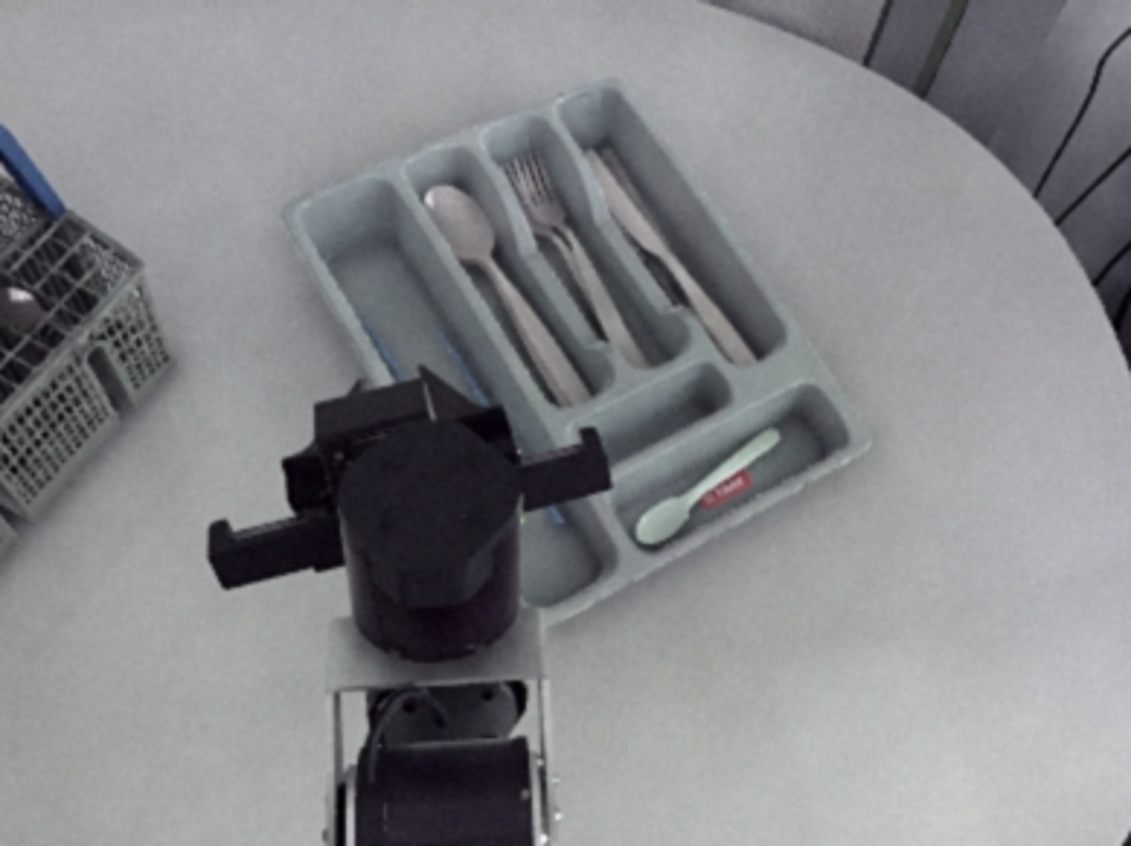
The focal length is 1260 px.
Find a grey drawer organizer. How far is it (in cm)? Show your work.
Position in the image: (353, 216)
Edge pixels: (442, 139), (709, 537)
Size in the image = √((709 - 442)² + (537 - 139)²) = 479 px
Real size ≈ 35.6 cm
Depth = focal length · real size / size in the image = 1260 · 35.6 / 479 = 93.6 cm
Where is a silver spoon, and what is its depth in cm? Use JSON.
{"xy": [475, 234], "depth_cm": 95.0}
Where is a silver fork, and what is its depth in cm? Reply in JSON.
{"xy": [609, 327], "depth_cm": 92.7}
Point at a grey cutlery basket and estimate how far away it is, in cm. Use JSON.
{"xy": [59, 251], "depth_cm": 81.5}
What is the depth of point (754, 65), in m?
1.080
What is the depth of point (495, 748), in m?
0.408
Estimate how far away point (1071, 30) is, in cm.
115.4
